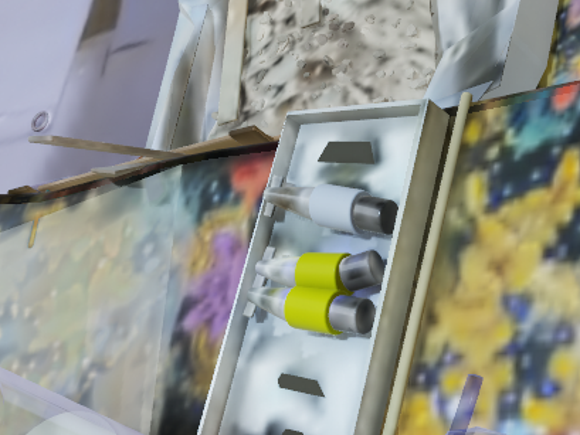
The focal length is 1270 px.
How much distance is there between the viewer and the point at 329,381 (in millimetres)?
311

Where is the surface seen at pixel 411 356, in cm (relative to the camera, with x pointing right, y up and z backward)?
(2.9, -3.3, -30.2)

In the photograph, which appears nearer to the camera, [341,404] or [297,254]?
[341,404]

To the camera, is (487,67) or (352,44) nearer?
(487,67)

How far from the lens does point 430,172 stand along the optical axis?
12.55 inches

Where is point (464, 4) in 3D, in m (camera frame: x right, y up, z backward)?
(0.069, 0.084, -0.501)

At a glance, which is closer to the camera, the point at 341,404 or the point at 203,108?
the point at 341,404

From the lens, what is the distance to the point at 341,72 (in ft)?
1.63

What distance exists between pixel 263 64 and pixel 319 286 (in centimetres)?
23.3

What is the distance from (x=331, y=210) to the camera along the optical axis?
31.9 cm

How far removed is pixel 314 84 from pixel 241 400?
0.21 meters

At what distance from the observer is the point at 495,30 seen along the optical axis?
45.4 centimetres

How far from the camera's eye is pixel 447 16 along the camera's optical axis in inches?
19.85

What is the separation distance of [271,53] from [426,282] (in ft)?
0.79

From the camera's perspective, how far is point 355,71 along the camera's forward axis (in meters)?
0.50

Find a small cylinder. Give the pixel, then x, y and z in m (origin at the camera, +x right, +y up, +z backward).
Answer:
(338, 308), at (0.012, -0.022, -0.306)

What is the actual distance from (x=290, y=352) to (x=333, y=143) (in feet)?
0.19

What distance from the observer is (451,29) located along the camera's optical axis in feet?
1.64
